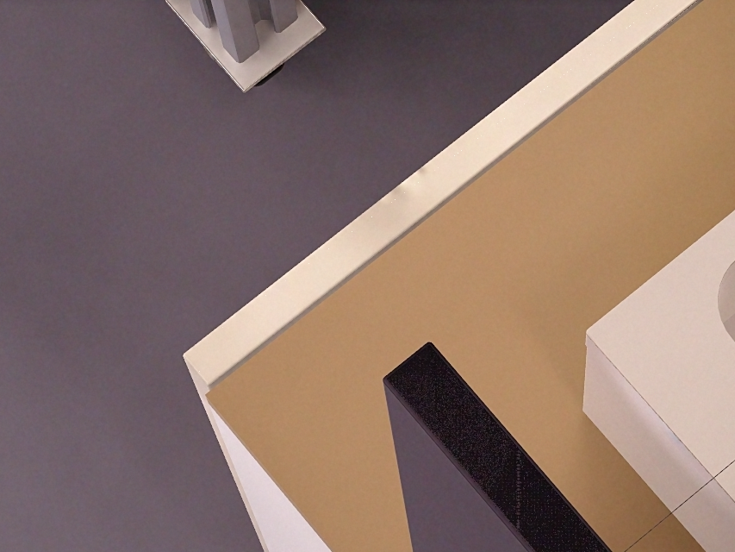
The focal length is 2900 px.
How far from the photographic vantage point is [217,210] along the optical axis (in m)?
1.54

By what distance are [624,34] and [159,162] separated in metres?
0.52

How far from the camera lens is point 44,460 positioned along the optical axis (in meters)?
1.51

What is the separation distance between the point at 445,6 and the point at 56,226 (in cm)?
24.1

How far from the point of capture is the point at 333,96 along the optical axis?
1558mm

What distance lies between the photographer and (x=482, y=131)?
107.1 centimetres

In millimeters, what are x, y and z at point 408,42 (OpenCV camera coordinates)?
(22, -126, 1565)

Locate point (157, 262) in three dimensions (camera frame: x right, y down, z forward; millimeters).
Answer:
(-111, -7, 1535)

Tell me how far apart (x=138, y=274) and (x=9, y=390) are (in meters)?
0.09

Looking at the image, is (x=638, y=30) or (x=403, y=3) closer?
(x=638, y=30)

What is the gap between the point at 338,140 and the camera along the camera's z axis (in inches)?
61.04

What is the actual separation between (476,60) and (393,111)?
53 millimetres

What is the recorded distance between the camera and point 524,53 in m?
1.56

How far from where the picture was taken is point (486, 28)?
5.134 ft

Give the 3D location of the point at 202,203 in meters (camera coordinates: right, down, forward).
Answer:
(-0.088, -0.039, 1.544)

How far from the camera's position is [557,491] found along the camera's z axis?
1.769ft

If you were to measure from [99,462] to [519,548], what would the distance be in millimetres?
976

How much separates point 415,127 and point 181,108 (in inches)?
4.99

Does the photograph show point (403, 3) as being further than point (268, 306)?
Yes

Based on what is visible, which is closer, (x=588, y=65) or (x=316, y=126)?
(x=588, y=65)

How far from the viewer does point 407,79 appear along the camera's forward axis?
5.113 ft
